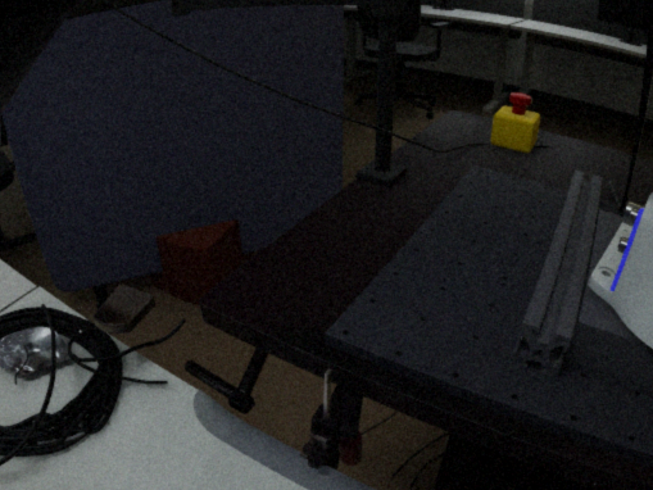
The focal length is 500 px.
From the camera's viewpoint, the closer of the small plastic bag located at (10, 349) and the emergency stop box located at (515, 132) is the small plastic bag.
Of point (320, 322) and point (534, 221), the camera is closer to point (320, 322).
Comparing point (636, 330) with point (279, 294), the nearer to the camera is point (636, 330).
Point (131, 414) and point (181, 0) differ in depth, and the closer of them is point (131, 414).
Along the camera's viewing axis, point (391, 235) is 0.57 m out.
The Euclidean distance from the emergency stop box located at (515, 132) to the small plastic bag located at (10, 349) measures 0.81 m.
